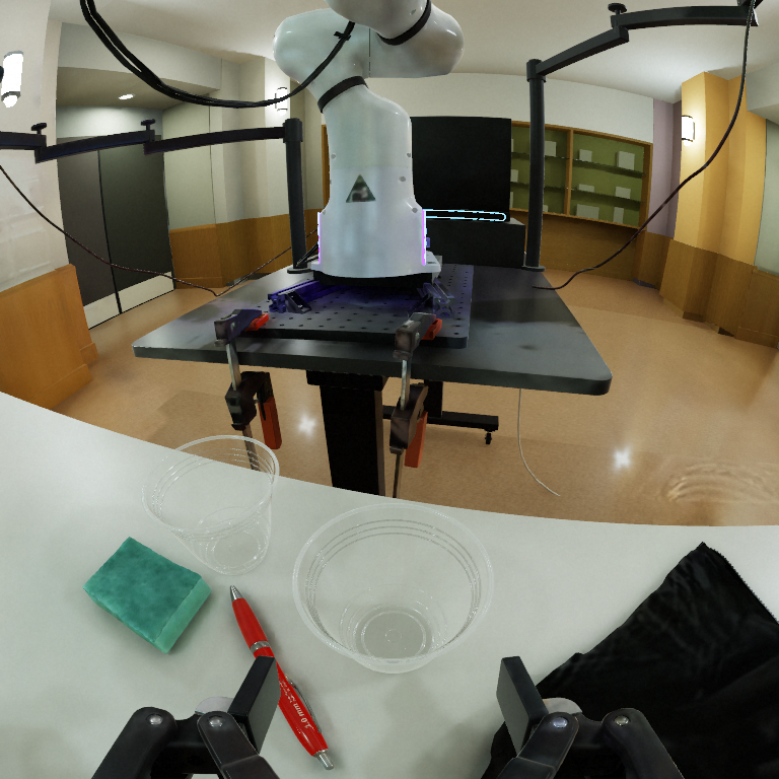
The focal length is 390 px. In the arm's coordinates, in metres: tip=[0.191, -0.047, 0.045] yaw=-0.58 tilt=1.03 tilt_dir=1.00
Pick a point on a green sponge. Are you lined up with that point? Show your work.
Green sponge: at (138, 581)
Spot straight below the gripper: (390, 704)
Error right in the picture ≈ -0.170 m
Error up in the picture ≈ 0.056 m
Picture right, in the arm's axes = (cos(yaw), sin(yaw)) = (cos(-0.58), sin(-0.58)) = (0.836, -0.548)
Picture up, in the arm's axes = (-sin(yaw), cos(yaw)) = (0.548, 0.836)
Move = error right × picture right + error up × picture up = -0.170 × (0.836, -0.548) + 0.056 × (0.548, 0.836) = (-0.111, 0.140) m
Target = tip + move = (0.191, -0.047) + (-0.111, 0.140) = (0.080, 0.093) m
Length of the move = √((-0.111)² + 0.140²) = 0.179 m
Lined up (within 0.02 m)? 0.179 ≥ 0.02, so no
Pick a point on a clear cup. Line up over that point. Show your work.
Clear cup: at (229, 516)
Spot straight below the gripper: (390, 704)
Error right in the picture ≈ -0.127 m
Error up in the picture ≈ 0.137 m
Picture right, in the arm's axes = (cos(yaw), sin(yaw)) = (cos(-0.58), sin(-0.58)) = (0.836, -0.548)
Picture up, in the arm's axes = (-sin(yaw), cos(yaw)) = (0.548, 0.836)
Move = error right × picture right + error up × picture up = -0.127 × (0.836, -0.548) + 0.137 × (0.548, 0.836) = (-0.031, 0.184) m
Target = tip + move = (0.191, -0.047) + (-0.031, 0.184) = (0.160, 0.137) m
Length of the move = √((-0.031)² + 0.184²) = 0.187 m
Already lined up (within 0.02 m)? 0.187 ≥ 0.02, so no
